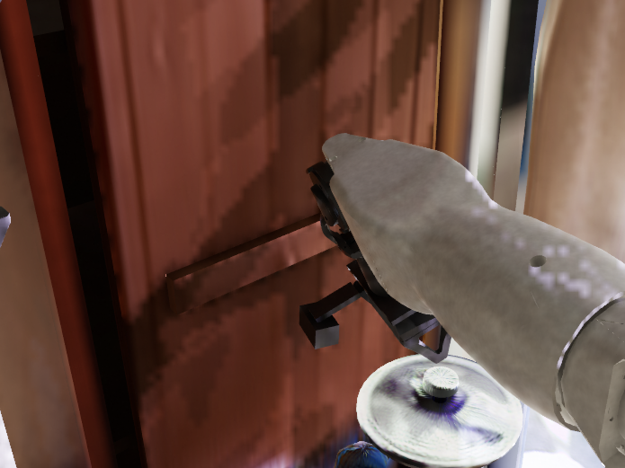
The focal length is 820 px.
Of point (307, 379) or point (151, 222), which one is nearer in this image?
point (151, 222)

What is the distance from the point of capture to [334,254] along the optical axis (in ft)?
3.06

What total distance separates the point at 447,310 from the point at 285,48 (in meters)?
0.35

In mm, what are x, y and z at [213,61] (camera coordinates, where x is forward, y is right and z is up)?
(729, -88, 153)

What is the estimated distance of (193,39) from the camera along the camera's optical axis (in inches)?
27.87

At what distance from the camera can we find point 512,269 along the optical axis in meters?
0.49

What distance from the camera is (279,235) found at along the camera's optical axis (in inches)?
33.48

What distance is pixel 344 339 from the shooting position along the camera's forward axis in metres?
1.00

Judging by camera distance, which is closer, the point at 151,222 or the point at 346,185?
the point at 346,185

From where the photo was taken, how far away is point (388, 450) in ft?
2.84

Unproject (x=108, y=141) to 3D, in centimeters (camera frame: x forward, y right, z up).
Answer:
(69.9, -17.2, 7.8)

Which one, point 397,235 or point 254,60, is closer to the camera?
point 397,235

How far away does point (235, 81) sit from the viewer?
2.466 ft

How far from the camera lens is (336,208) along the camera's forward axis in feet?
2.29

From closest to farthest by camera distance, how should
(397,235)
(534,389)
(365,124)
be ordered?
(534,389)
(397,235)
(365,124)

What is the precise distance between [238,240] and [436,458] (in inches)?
11.96

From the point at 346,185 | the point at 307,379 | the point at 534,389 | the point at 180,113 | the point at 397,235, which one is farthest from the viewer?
the point at 307,379

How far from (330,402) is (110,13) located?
1.892 ft

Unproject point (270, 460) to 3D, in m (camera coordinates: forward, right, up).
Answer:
(1.012, -0.051, -0.275)

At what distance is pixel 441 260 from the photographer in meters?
0.54

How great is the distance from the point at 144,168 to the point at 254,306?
0.733 feet

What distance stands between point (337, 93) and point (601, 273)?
0.43 metres

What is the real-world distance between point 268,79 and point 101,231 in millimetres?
208
